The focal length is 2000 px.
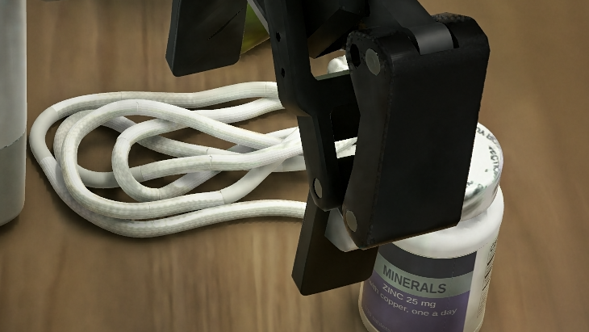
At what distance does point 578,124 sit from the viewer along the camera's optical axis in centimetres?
80.1

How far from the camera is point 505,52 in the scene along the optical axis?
827 millimetres

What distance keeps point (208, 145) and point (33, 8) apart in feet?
0.347

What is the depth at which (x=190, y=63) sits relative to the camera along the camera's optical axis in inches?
23.22

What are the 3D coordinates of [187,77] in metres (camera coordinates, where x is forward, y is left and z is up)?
(0.807, 0.043, 0.035)

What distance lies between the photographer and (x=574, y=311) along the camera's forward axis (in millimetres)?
735

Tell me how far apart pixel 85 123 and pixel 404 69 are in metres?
0.330

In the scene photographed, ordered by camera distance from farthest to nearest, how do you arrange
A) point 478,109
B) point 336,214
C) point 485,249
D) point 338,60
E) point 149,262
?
point 338,60 > point 149,262 > point 485,249 > point 336,214 > point 478,109

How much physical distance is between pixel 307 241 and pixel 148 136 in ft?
0.857

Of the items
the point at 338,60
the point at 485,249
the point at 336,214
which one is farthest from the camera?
the point at 338,60

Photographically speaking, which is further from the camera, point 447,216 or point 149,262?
point 149,262

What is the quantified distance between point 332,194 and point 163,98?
0.982 feet

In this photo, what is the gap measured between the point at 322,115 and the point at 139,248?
0.853 feet

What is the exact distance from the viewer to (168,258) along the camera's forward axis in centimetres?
74.3

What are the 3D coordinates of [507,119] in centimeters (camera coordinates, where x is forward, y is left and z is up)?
(80.1, -8.5, 1.9)

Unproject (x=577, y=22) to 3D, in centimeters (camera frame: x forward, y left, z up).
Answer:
(84.2, -11.9, 6.0)

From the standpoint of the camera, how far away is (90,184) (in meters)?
0.761

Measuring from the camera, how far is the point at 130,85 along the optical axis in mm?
803

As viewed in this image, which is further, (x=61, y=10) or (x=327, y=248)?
(x=61, y=10)

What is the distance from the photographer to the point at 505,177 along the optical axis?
0.779 m

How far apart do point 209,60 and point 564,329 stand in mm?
205

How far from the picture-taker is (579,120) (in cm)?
80.2

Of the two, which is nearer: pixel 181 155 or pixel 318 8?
pixel 318 8
